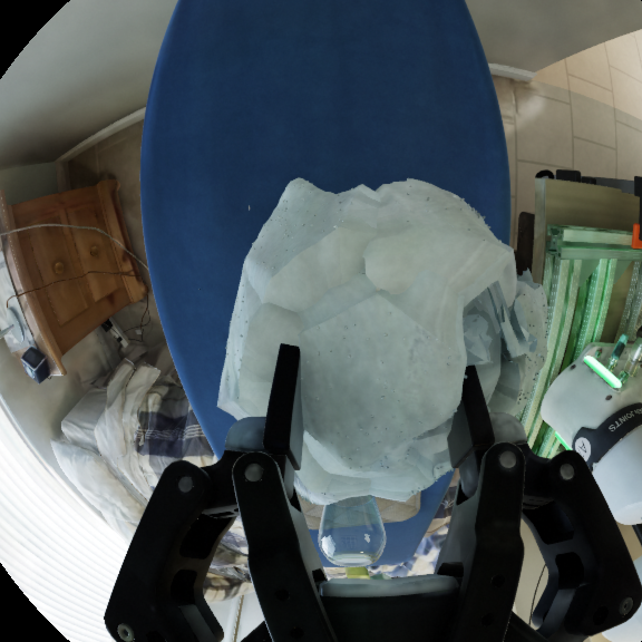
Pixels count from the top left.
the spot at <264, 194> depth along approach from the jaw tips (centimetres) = 15.1
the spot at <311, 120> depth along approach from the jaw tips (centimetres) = 16.9
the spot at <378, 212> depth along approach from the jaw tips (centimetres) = 2.5
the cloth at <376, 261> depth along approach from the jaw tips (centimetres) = 0.6
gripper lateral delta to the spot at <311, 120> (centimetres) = 3.9 left
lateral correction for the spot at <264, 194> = left
